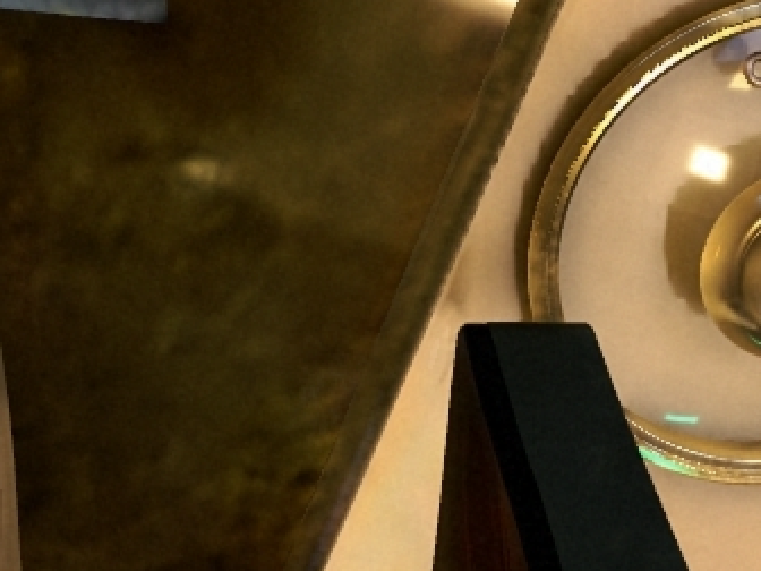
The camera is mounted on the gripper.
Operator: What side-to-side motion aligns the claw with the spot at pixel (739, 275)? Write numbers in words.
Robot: right: six inches
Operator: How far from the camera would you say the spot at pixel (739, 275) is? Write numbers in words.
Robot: seventeen inches
